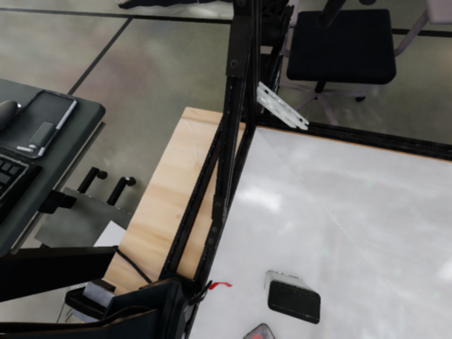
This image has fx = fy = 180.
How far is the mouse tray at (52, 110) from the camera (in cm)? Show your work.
Actual size ≈ 15.9 cm
Edge pixels: (16, 153), (56, 93)
Size in the image = √((56 - 16)² + (153 - 93)²) = 72 px
Depth = focal length × actual size / size in the image = 180 × 15.9 / 72 = 39.8 cm
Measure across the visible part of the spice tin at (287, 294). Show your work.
Actual size ≈ 7.9 cm
Edge pixels: (264, 287), (320, 305)
Size in the image = √((320 - 264)² + (305 - 287)²) = 59 px
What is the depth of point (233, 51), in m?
0.197
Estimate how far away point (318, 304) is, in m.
0.204
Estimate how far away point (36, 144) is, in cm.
36.7
